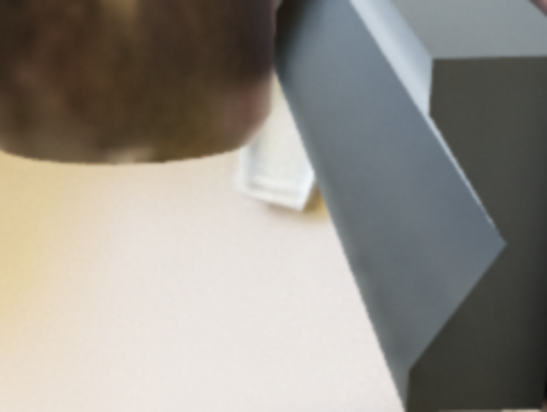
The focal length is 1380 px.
Out of the point at (222, 125) and the point at (509, 189), closest to the camera is the point at (509, 189).
The point at (240, 80) is farther from the camera than the point at (394, 46) by 5 centimeters.
The camera is separated from the point at (509, 66) by 7 centimeters.
From where the picture was taken, the point at (365, 91) is about 10 centimeters away.
From the point at (222, 125) to the point at (511, 84) it is 6 centimeters.
